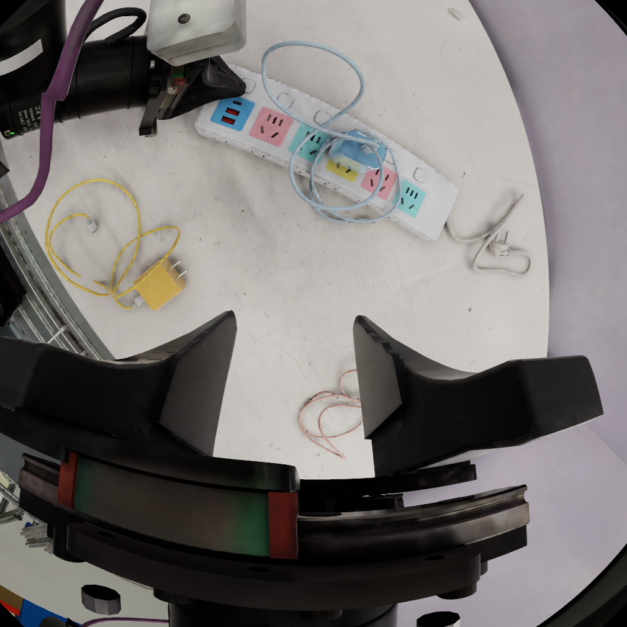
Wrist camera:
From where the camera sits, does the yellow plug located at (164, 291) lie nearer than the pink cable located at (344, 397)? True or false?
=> True.
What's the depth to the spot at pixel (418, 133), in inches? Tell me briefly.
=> 11.9 inches or so.
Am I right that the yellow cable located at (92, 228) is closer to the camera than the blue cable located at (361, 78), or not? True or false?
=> False.
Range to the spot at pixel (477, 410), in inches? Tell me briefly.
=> 1.8 inches.
